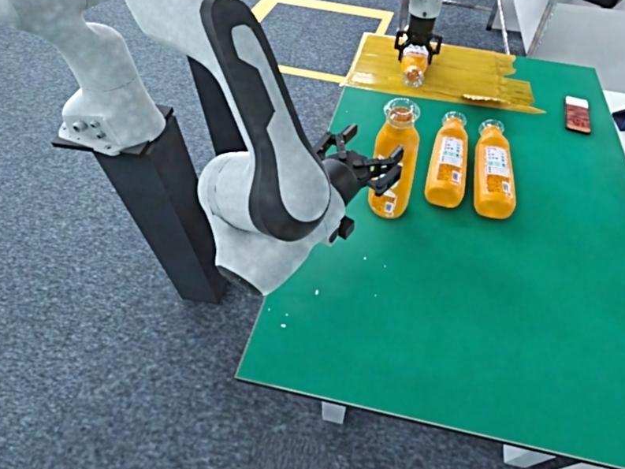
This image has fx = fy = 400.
**Question:** Which is nearer in depth, pixel (x=318, y=69) or the orange bottle at (x=448, y=170)?
**Answer:** The orange bottle at (x=448, y=170).

**Question:** Estimate the camera's range to pixel (x=549, y=119).
**Answer:** 107.1 cm.

**Question:** Tell me the distance from the viewpoint to pixel (x=106, y=116).
**Answer:** 86.4 cm.

**Question:** Please compute the straight-line distance between pixel (x=106, y=116) and the orange bottle at (x=448, y=170).
**Answer:** 74.1 cm.

